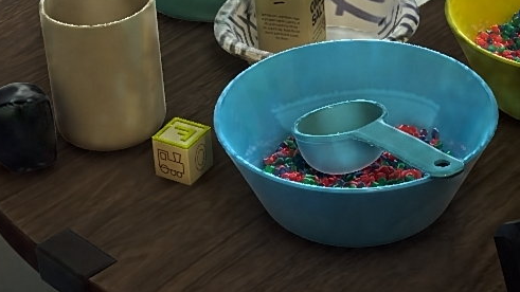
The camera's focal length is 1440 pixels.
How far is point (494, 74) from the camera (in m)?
0.957
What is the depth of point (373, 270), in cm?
87.0
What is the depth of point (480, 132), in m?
0.893
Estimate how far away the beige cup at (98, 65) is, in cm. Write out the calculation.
Actual size ≈ 7.7 cm
Edge pixels: (48, 72), (160, 57)
Apparent size = √((160 - 48)² + (72 - 57)²) = 113 px
Depth = focal length · actual size / apparent size = 1440 · 7.7 / 113 = 98.1 cm
